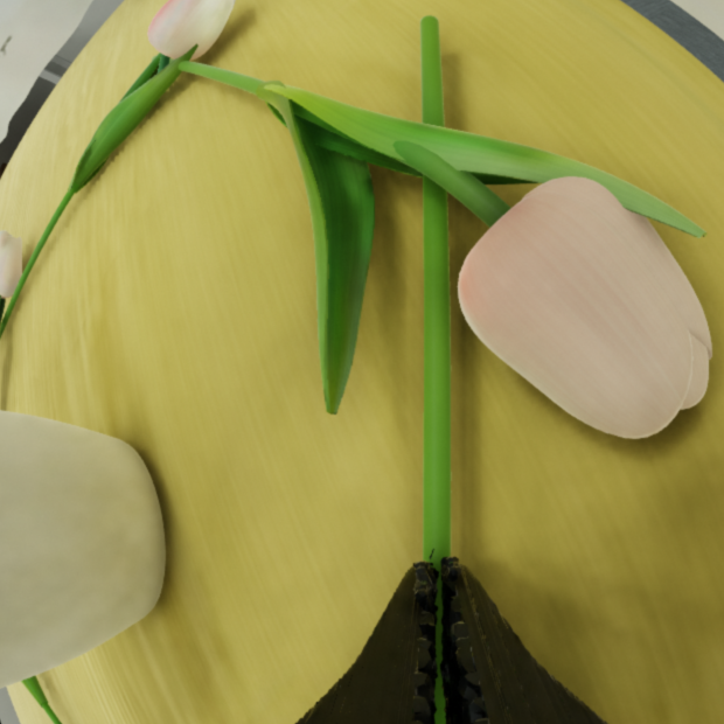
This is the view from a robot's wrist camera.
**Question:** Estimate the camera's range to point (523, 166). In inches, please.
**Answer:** Somewhere near 2.7 inches.

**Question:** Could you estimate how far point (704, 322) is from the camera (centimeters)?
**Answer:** 5.9 centimeters from the camera.

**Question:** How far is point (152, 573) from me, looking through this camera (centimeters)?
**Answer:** Depth: 13.4 centimeters.

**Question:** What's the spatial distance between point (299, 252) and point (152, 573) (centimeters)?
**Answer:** Roughly 11.3 centimeters.

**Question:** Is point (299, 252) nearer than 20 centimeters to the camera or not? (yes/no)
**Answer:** Yes

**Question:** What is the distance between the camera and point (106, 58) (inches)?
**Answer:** About 12.3 inches.

